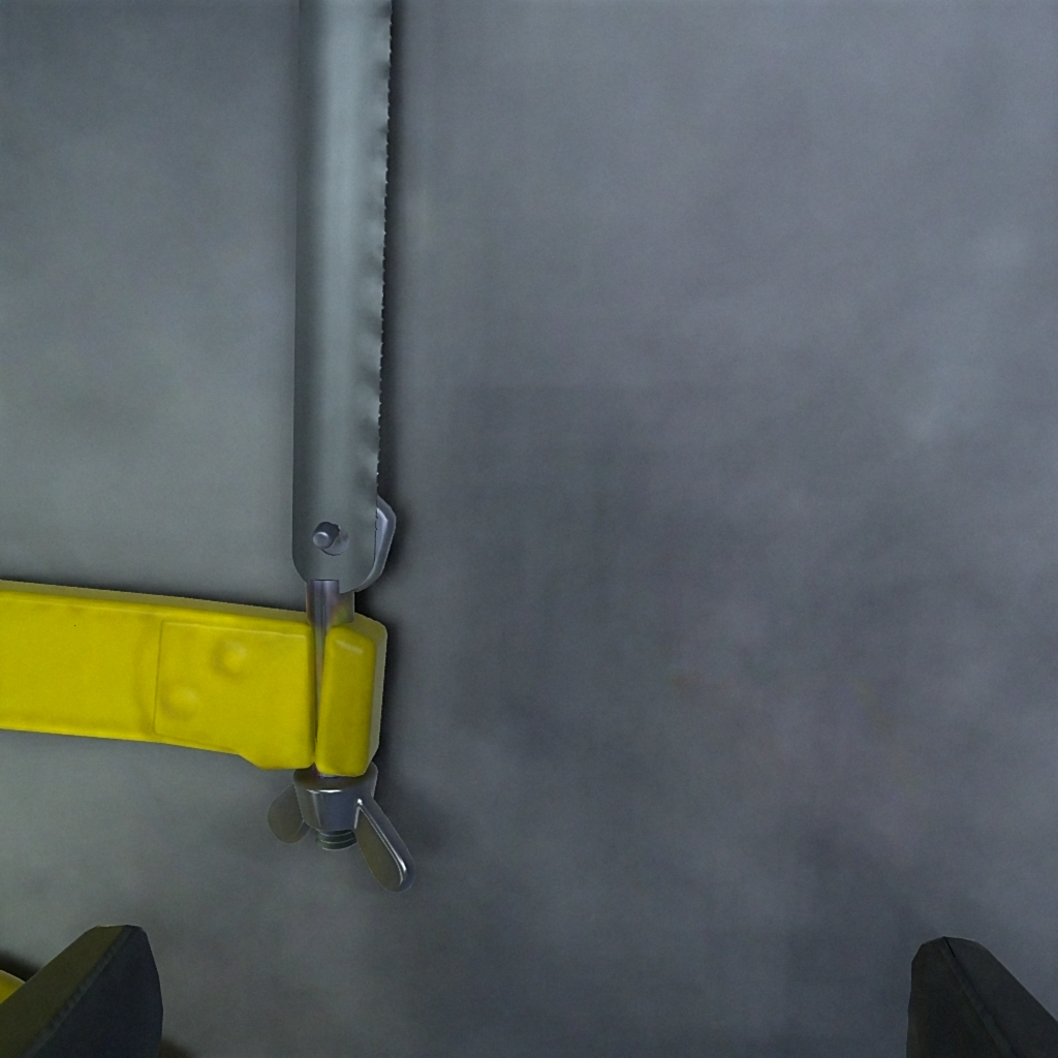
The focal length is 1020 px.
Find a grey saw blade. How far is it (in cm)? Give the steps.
Position in the image: (344, 332)
Opposite edges: (295, 295), (383, 296)
Span in the image = sqrt((383 - 295)^2 + (296 - 295)^2) = 88 px
Actual span ≈ 1.0 cm
Depth = focal length * actual span / span in the image = 1020 * 1.0 / 88 = 11.6 cm
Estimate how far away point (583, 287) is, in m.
0.13
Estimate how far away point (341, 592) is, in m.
0.13
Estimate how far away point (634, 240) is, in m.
0.13
